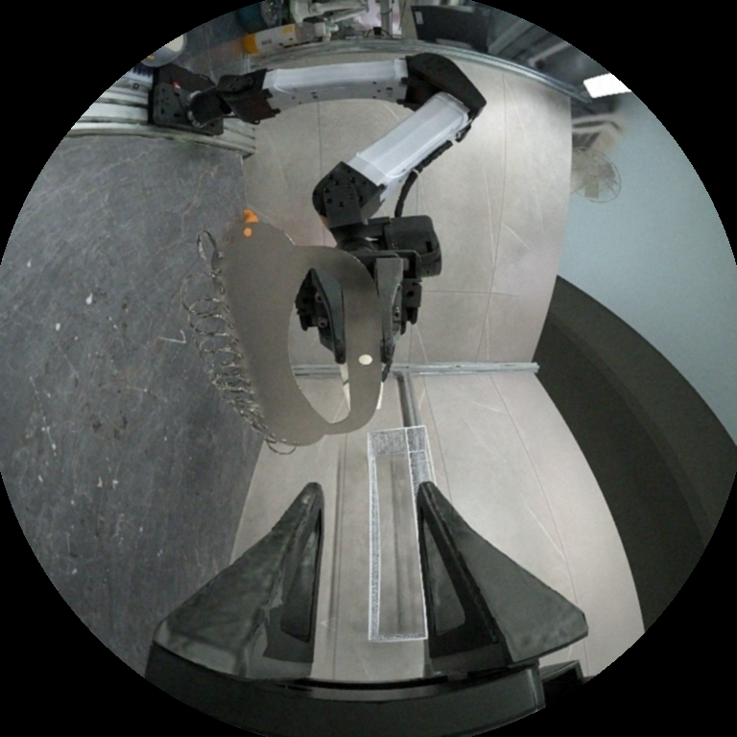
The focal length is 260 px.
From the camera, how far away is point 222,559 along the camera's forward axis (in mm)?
359

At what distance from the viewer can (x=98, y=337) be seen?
17.9 cm

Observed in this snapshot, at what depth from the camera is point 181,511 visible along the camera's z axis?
0.293 meters

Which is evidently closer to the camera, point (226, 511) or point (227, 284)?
point (227, 284)

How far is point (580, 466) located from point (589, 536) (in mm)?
220

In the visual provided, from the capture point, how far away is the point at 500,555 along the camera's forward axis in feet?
0.154

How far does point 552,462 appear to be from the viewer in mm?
582

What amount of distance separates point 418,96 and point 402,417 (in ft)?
2.460

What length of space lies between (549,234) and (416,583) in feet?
3.258

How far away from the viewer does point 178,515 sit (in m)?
0.283

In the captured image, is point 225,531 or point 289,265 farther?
point 225,531

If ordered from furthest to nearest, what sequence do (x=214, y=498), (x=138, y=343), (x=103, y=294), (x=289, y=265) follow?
(x=214, y=498), (x=138, y=343), (x=103, y=294), (x=289, y=265)

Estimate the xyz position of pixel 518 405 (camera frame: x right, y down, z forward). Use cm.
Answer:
(49.5, 12.2, 76.7)

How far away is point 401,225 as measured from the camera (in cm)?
25.4

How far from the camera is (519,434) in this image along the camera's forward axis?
2.213ft

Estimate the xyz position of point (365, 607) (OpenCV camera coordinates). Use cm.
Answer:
(-0.6, 45.4, 35.4)

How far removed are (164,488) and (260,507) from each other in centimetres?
30.5
